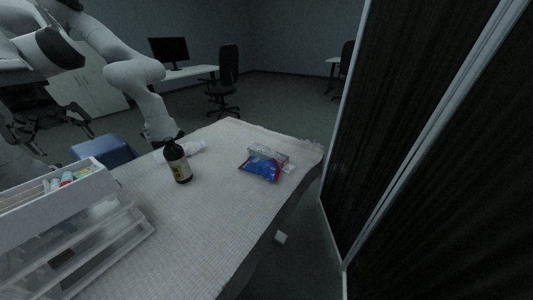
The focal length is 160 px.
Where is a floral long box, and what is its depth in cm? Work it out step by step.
Position in the image: (266, 151)
Opposite edges: (251, 145), (294, 168)
Size in pixels = √((294 - 251)² + (168 - 145)²) = 49 px
Actual size ≈ 22.8 cm
Depth = focal length · actual size / size in pixels = 160 · 22.8 / 49 = 74.4 cm
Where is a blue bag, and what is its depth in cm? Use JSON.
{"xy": [252, 162], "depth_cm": 68.7}
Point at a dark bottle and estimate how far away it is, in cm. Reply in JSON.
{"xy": [179, 164], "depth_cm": 57.6}
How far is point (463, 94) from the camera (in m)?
0.340
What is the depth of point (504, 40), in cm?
28.6
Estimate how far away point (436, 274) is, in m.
0.331
